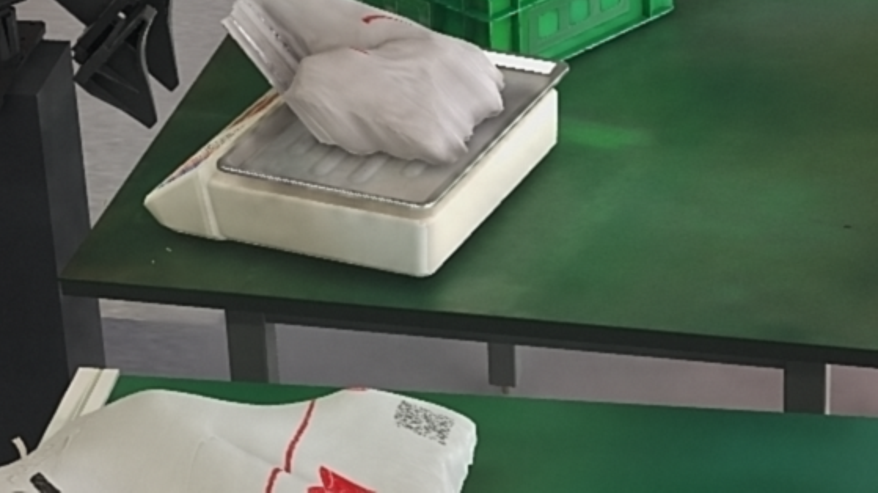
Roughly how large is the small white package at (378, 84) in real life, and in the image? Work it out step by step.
Real span ≈ 26.8 cm
Edges: (224, 17), (474, 126)
Apparent span = sqrt((474 - 224)^2 + (126 - 17)^2) = 273 px
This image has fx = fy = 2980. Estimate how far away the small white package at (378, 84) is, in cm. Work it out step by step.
Depth = focal length * real span / apparent span = 2980 * 26.8 / 273 = 292.5 cm
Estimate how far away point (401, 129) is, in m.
2.884
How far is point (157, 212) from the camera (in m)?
2.944
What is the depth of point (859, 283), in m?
2.808
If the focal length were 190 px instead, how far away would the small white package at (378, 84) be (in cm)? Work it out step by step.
Depth = focal length * real span / apparent span = 190 * 26.8 / 273 = 18.7 cm
